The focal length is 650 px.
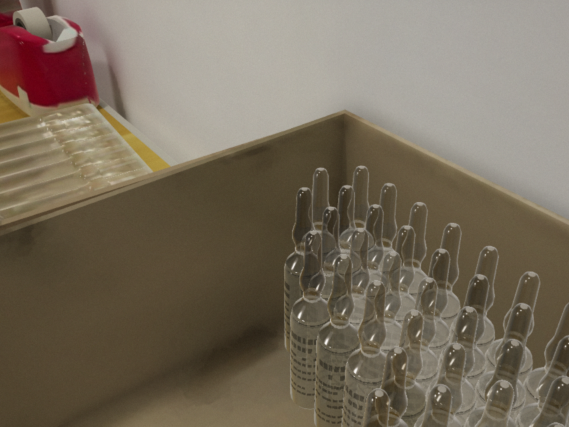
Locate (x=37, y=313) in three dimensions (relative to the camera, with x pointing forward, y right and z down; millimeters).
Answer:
(253, -96, 39)

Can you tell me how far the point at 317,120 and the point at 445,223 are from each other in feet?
0.24

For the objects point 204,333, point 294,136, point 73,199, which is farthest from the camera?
point 204,333

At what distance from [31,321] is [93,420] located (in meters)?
0.07

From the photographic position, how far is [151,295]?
28.5 cm

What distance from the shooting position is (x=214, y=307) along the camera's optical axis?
312 millimetres

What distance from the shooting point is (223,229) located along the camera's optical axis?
292 mm

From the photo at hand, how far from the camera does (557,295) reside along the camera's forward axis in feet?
0.81

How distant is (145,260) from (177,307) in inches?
1.39

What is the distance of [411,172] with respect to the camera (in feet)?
0.93

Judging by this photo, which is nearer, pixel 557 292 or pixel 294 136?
pixel 557 292

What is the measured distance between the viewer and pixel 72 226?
0.795 feet

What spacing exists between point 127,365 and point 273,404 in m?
0.07

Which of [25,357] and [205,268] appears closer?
[25,357]

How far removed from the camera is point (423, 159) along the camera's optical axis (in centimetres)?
27.5

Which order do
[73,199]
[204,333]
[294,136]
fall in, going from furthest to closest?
[204,333]
[294,136]
[73,199]

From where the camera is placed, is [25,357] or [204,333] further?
[204,333]

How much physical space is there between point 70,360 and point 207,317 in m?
0.07

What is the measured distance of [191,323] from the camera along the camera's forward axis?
308 millimetres

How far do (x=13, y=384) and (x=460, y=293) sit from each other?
192mm

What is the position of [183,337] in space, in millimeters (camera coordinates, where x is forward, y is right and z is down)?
(309, -48, 59)

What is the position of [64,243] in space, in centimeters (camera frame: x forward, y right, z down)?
(24.4, -8.3, 1.1)

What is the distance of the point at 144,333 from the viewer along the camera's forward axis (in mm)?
293
